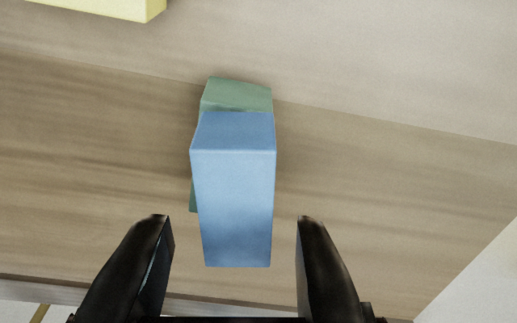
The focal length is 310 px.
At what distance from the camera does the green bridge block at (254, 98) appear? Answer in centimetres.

Approx. 13cm

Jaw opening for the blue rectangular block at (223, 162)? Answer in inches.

Approx. 1in

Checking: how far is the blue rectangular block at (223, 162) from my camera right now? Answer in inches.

Approx. 4in

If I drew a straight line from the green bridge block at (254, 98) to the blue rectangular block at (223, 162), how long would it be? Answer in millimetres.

Approx. 41mm

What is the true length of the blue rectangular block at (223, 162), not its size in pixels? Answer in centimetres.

Approx. 7cm

